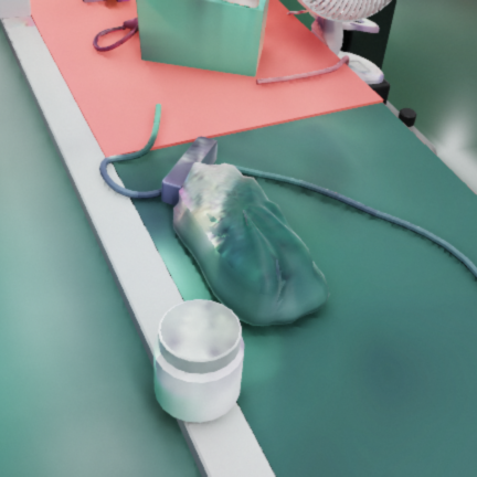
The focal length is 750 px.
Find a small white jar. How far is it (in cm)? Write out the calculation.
Position in the image: (183, 373)
Edge pixels: (198, 299), (198, 422)
Size in the image = 422 - 299 = 123 px
Physical size: about 7.6 cm
Depth = focal length * physical size / size in the image = 750 * 7.6 / 123 = 46.3 cm
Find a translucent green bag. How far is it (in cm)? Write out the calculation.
Position in the image: (262, 254)
Edge pixels: (200, 270), (285, 218)
Size in the image = sqrt((285 - 200)^2 + (270 - 218)^2) = 100 px
Physical size: about 7.6 cm
Depth = focal length * physical size / size in the image = 750 * 7.6 / 100 = 57.0 cm
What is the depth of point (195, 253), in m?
0.563
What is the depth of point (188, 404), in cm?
45.2
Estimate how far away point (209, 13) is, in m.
0.753
